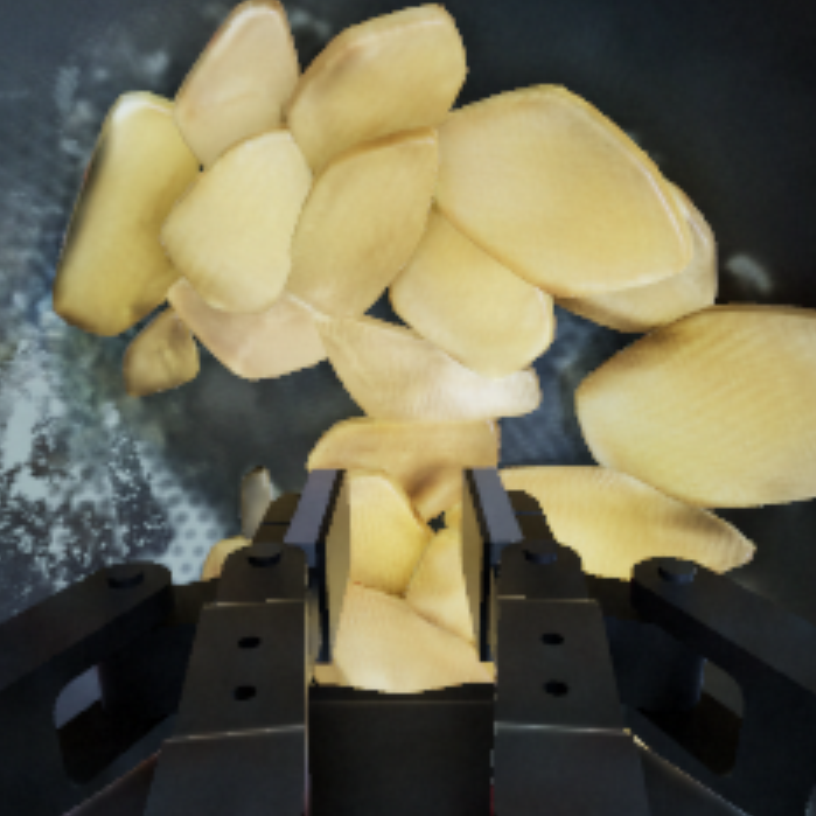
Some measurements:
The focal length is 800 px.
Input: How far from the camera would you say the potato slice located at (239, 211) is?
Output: approx. 20.3 centimetres
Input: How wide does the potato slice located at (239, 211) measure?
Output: approx. 3.0 centimetres
